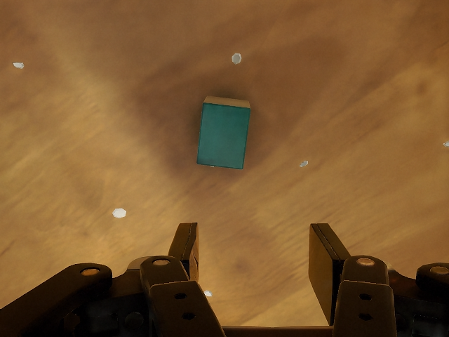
the green block side relative to gripper (left/right) ... Left
gripper tip distance to the spot at pixel [358, 121] ... 0.120 m
the green block forward separation from fingertips along the approach axis ... 0.062 m
